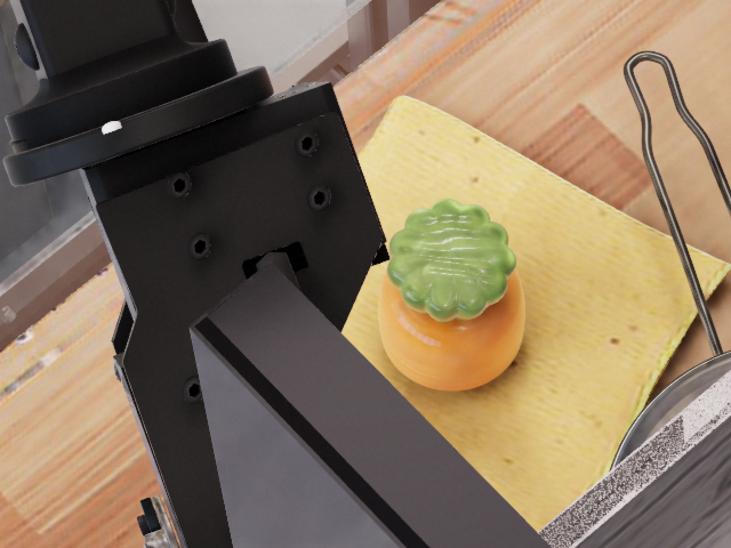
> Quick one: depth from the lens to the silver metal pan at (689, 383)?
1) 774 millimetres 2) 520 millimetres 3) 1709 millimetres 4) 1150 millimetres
1
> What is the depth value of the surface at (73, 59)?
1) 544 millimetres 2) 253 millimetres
1
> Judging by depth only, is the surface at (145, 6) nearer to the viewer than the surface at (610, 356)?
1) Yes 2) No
1
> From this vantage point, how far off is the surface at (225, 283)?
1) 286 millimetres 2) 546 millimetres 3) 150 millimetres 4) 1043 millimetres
2
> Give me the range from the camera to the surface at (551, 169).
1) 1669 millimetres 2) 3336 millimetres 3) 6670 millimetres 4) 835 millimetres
4
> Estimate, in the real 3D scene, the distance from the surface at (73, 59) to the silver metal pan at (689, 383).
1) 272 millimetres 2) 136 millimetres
1
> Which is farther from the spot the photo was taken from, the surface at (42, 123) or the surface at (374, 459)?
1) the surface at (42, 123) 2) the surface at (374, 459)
1
